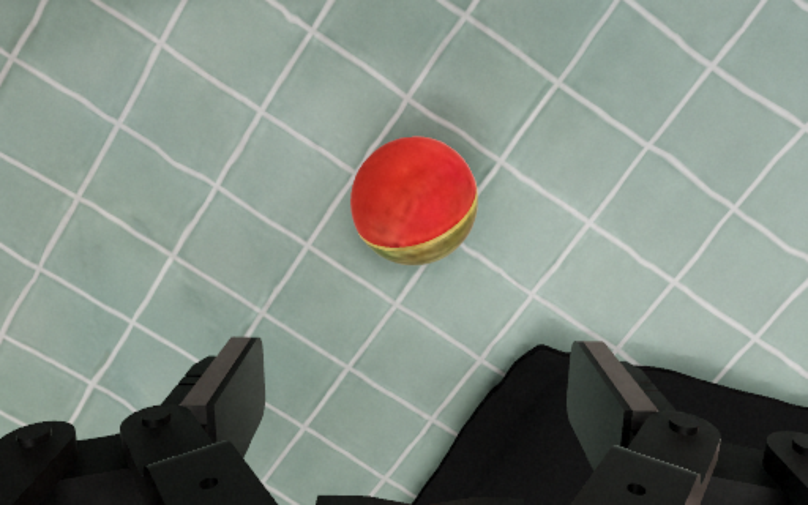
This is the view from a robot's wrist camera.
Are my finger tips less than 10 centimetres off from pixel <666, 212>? No
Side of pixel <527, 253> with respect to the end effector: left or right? Right
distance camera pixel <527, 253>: ~25.5 centimetres
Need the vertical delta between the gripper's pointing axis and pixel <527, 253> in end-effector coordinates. 0.4 centimetres up
